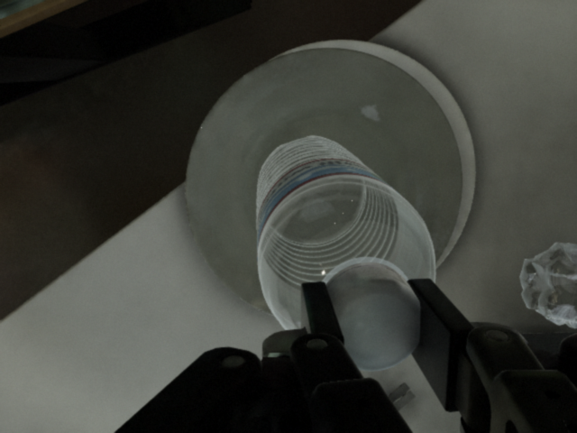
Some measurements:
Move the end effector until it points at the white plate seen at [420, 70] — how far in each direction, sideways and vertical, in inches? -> 2.7 right / 2.8 up
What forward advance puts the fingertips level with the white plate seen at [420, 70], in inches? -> 7.1
